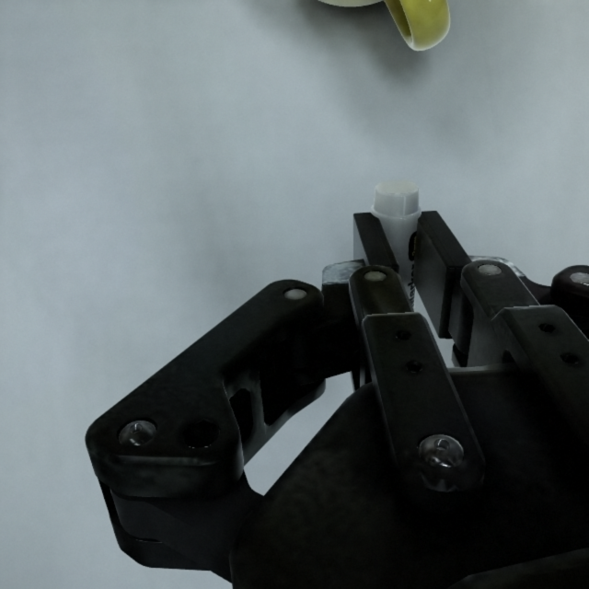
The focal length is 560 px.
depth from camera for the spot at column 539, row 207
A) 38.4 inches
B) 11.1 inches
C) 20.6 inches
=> B)
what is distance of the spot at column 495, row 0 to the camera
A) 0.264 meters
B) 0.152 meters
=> A)
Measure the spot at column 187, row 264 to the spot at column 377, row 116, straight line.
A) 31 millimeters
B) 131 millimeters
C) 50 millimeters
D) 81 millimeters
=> B)
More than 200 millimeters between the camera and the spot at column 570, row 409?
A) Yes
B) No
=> B)
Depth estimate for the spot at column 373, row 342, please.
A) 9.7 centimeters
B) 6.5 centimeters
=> A)
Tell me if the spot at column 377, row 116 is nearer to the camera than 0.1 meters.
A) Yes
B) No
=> B)
